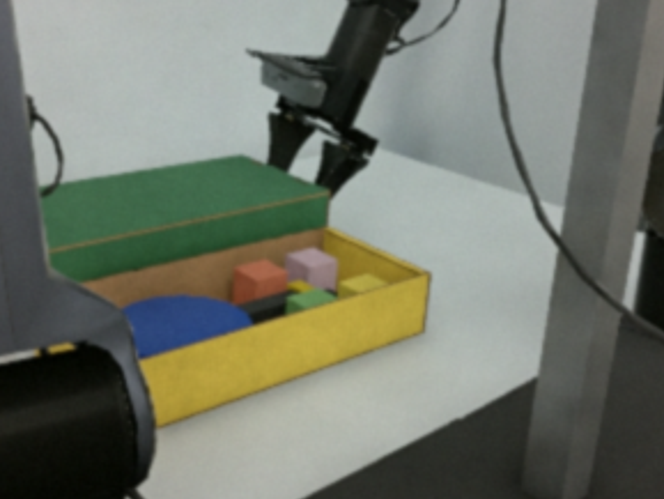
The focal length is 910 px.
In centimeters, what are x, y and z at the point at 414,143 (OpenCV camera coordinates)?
(13.6, -17.4, 148.8)

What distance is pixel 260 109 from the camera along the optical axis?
4.061ft

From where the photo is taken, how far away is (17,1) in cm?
96.0

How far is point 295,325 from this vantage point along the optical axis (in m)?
0.696

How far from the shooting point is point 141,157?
112.9cm

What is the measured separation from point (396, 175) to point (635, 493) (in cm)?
76.0

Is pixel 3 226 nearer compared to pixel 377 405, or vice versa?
pixel 3 226

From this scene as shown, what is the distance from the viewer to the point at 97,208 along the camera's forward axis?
0.798 meters

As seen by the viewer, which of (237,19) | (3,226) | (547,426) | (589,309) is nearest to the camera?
(3,226)

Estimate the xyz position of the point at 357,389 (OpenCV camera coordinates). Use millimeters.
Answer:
(20, 109, 710)

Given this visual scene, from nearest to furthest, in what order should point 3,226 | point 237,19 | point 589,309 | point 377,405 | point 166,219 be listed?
point 3,226 < point 589,309 < point 377,405 < point 166,219 < point 237,19

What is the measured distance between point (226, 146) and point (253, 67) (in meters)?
0.111

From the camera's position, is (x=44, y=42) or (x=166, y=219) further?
(x=44, y=42)

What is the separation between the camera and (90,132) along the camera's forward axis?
1.069 metres

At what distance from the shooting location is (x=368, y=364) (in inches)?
29.53

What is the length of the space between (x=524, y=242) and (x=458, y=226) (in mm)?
84

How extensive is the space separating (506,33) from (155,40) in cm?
71.7

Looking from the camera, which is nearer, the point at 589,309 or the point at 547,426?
the point at 589,309

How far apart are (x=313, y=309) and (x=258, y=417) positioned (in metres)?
0.094

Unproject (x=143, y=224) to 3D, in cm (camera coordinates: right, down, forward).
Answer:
(-15.9, -2.2, 76.9)

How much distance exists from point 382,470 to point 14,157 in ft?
1.052

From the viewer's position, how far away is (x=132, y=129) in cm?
110.7

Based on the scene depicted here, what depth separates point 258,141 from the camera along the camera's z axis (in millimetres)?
1253
